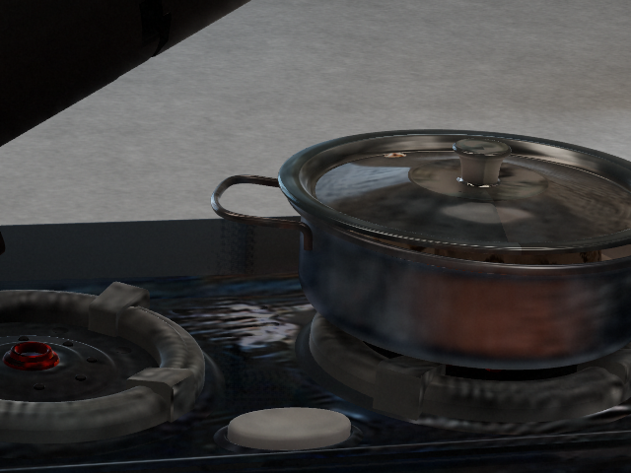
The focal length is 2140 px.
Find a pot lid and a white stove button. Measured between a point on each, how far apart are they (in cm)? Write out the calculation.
Pot lid: pixel (520, 187), depth ≈ 52.5 cm
White stove button: pixel (326, 425), depth ≈ 48.9 cm
Offset in the image plane ≈ 7.3 cm
Depth offset = 52.5 - 48.9 = 3.6 cm
Total distance = √(offset in the image plane² + depth offset²) = √(7.3² + 3.6²) = 8.1 cm
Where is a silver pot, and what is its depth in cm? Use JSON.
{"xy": [405, 292], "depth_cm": 49.7}
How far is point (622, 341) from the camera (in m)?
0.51
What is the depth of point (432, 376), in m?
0.51
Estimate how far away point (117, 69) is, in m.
0.44
